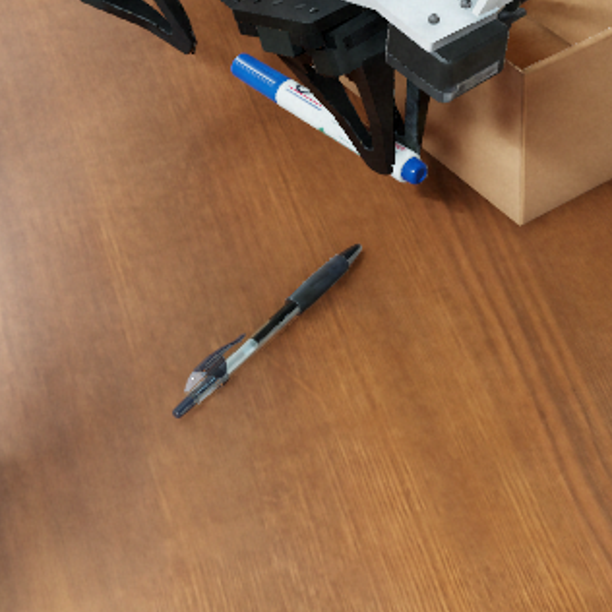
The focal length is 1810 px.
The camera depth at the surface at (374, 483) is 83.0 centimetres.
The camera sees the black pen @ (208, 380) at a depth of 86.7 centimetres.
Seen from the camera, the surface at (603, 324) lies at a depth of 90.0 centimetres.
The black pen @ (208, 380) and the surface at (473, 394) are 12.7 centimetres apart.
The surface at (417, 581) sits 78.8 centimetres from the camera.
The surface at (370, 401) and the surface at (374, 483) sit about 5.2 centimetres from each other.
